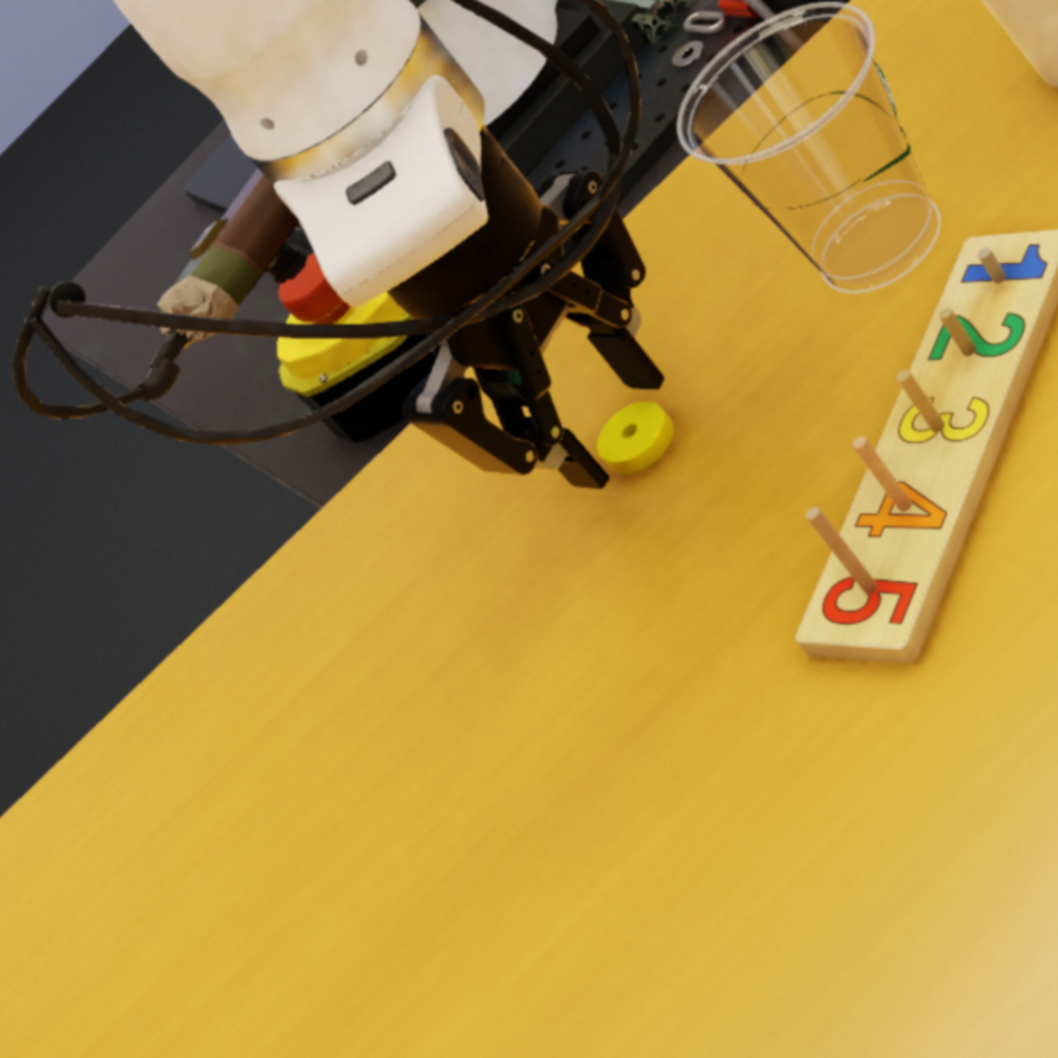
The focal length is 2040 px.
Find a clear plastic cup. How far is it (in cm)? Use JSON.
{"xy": [811, 69], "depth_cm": 91.7}
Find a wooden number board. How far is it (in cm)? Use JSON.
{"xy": [891, 514], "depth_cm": 81.0}
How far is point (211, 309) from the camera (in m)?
0.841
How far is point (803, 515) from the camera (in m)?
0.854
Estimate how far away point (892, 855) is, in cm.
72.0
